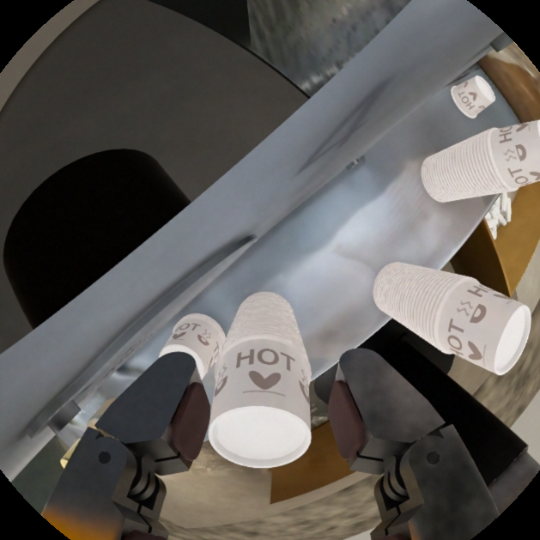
point x=333, y=74 further than 3 in from cam
[A] Yes
[B] No
A
Is it point x=237, y=349 or the white cup located at x=465, y=104 that's closer to the camera?
[A] the white cup located at x=465, y=104
[B] point x=237, y=349
B
Give me the range from the camera to point x=16, y=208.
[A] 6.8 in
[B] 13.4 in
A
Which would the camera see as farther away: point x=497, y=253 or point x=64, y=268?
[A] point x=64, y=268
[B] point x=497, y=253
B
Please determine how far apart point x=16, y=208 and the white cup located at x=465, y=104 are.
[A] 23.4 in
[B] 40.1 in
A
Point x=300, y=466 is how far from the camera?
[A] 39.8 in
[B] 84.5 in
[C] 18.8 in
[D] 179.3 in
A
